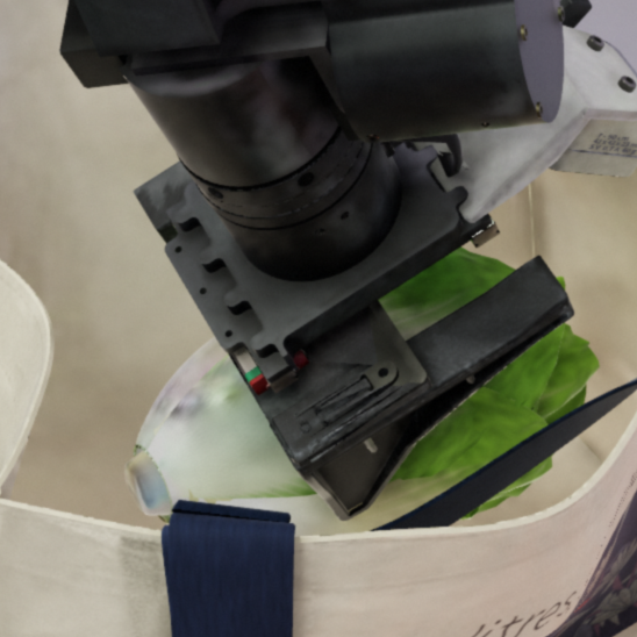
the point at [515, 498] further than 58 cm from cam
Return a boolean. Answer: true
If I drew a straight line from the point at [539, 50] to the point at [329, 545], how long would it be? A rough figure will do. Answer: Around 15 cm, point to point.
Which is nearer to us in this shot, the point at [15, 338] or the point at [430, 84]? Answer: The point at [430, 84] is in front.
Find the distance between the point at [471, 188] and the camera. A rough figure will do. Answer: Close to 71 cm.
